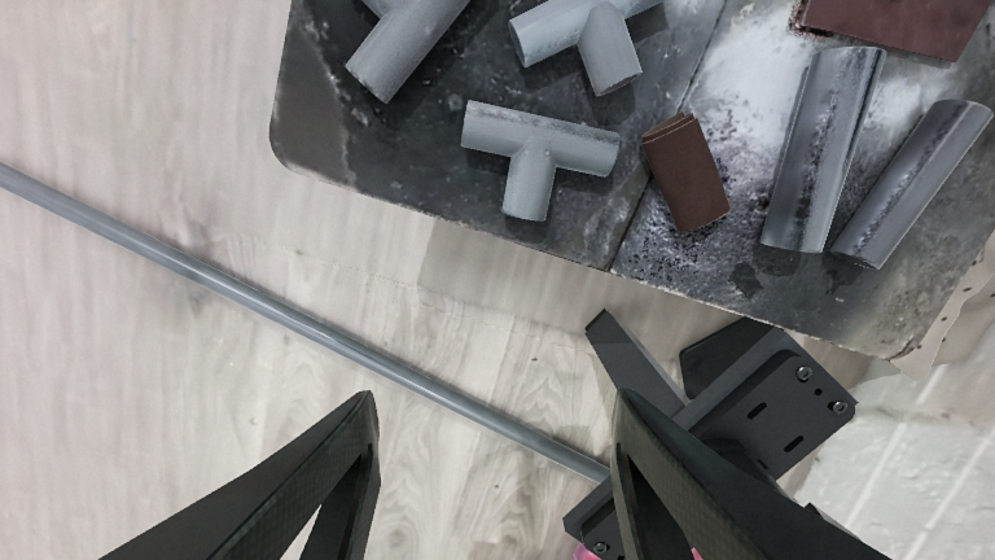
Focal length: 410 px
- Estimate how far the rolled brown sandpaper located at column 688, row 154 sits to the left or right of the gripper tips. Give it in centimetres. Digits only. Count right as positive.
= 11.0
- The grey pipe tee located at column 552, row 138 sideways from the fingers: how far, in centimetres? Digits only. Count right as positive.
= 3.2
- Pick whichever of the spot at pixel column 868, row 69 and the spot at pixel column 977, row 13 is closer to the fingertips.
= spot at pixel column 868, row 69
- The spot at pixel column 731, row 429 on the left side of the tool?
= No
- From where this photo was taken, how far away is the spot at pixel column 731, row 429, in centimetres? Digits only.
= 27.2
- What forward distance along the gripper's axis separates the fingertips from the grey pipe tee located at column 552, row 138, in centimetres? Digits only.
= 15.8
